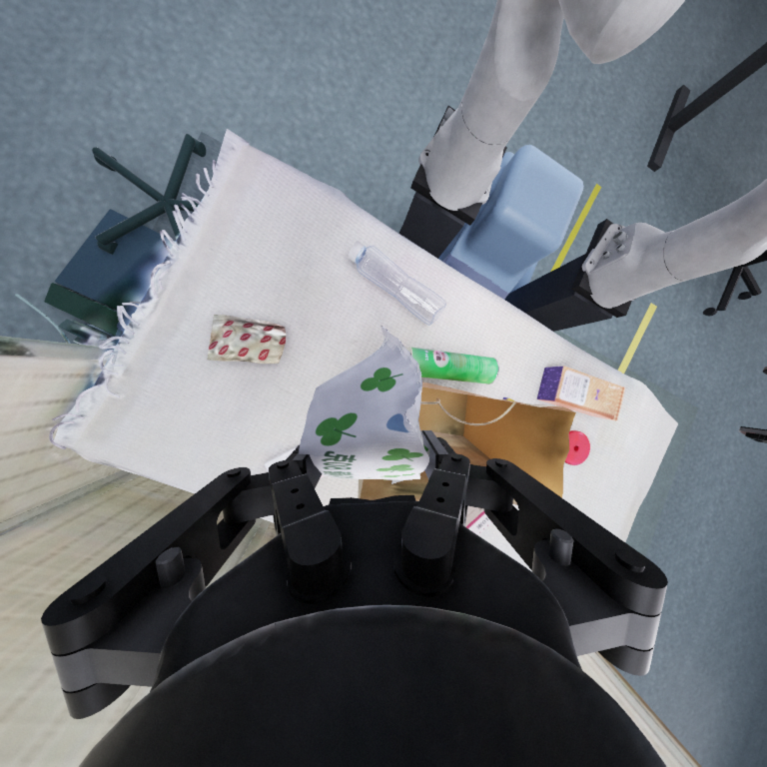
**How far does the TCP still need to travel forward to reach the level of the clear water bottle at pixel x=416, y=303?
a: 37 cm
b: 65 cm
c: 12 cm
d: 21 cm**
a: 37 cm

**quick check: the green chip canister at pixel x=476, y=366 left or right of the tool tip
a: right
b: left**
a: right

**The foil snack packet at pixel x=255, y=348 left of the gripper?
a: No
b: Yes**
b: Yes

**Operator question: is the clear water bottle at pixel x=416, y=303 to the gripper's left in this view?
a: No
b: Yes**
a: No

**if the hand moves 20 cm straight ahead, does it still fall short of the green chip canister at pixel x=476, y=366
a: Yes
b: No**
a: Yes

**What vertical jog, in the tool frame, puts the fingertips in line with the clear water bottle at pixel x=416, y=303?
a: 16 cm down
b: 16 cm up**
b: 16 cm up

